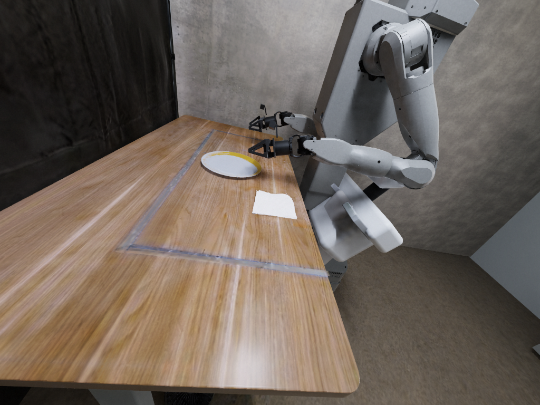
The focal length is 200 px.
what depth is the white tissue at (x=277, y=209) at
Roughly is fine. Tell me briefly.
Estimated at 0.67 m.
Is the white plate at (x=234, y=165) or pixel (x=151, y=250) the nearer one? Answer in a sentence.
The nearer one is pixel (x=151, y=250).
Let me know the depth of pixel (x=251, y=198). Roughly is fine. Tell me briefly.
0.70 m from the camera.
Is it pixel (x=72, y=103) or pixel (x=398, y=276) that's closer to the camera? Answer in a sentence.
Pixel (x=72, y=103) is closest.
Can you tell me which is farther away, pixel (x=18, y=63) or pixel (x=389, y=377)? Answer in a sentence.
Pixel (x=389, y=377) is more distant.
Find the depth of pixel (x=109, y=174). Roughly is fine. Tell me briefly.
Looks like 0.62 m.
